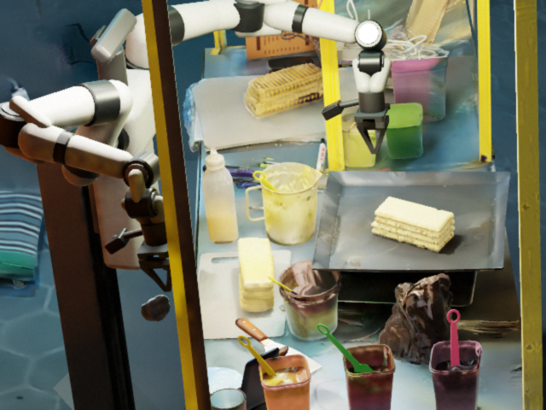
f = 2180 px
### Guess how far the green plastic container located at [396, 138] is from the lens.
5.12 m.

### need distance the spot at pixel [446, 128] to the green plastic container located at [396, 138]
0.19 m or so.

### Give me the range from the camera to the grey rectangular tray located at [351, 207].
It's roughly 4.75 m from the lens.

